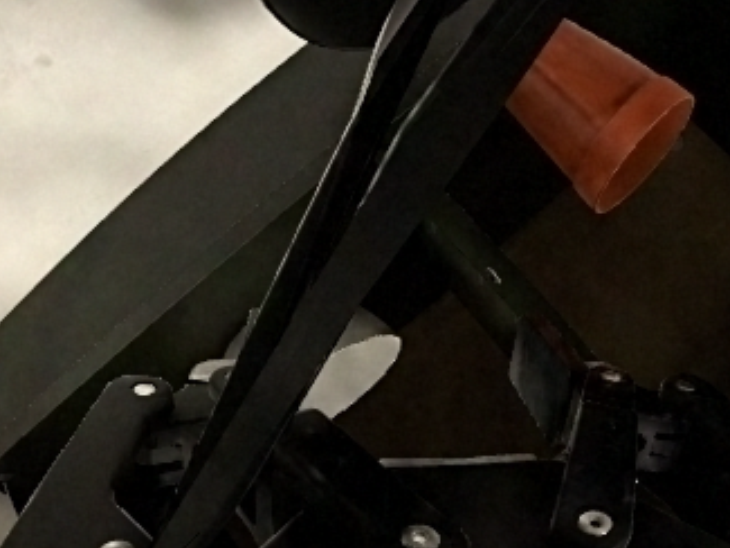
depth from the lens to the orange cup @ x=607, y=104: 23 cm
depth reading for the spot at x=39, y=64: 20 cm
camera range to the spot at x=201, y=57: 26 cm
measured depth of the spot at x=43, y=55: 20 cm
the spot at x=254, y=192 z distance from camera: 28 cm
